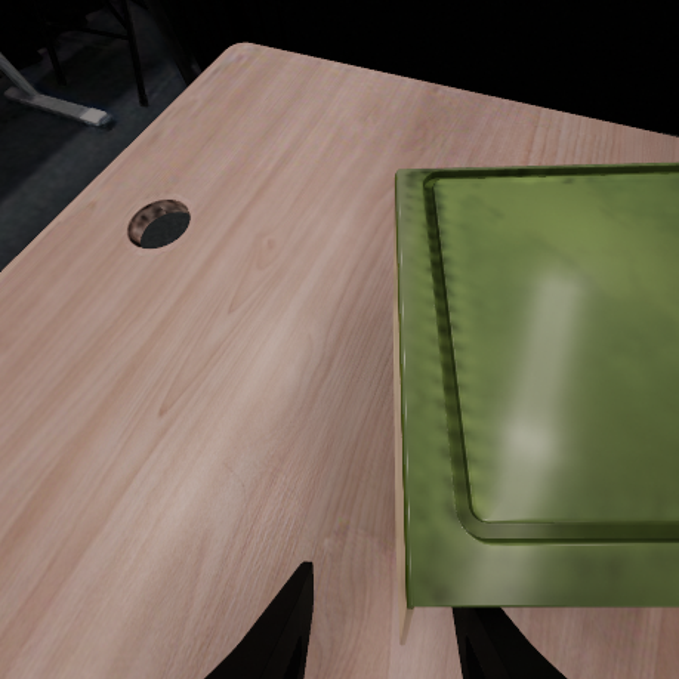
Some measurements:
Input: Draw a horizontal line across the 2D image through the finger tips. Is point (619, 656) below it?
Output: Yes.
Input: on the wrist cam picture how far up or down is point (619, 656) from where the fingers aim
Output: Down: 9.3 cm.
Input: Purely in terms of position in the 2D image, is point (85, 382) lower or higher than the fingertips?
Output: Higher.
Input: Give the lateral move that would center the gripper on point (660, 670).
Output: Right: 12.9 cm.
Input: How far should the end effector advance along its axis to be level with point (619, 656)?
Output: Approximately 5.1 cm.
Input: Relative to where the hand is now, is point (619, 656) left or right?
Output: Right.
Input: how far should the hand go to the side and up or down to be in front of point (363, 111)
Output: Left: 1.6 cm and up: 23.8 cm.
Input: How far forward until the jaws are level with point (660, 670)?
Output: Approximately 4.8 cm.
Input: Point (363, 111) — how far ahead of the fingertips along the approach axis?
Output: Approximately 25.9 cm.
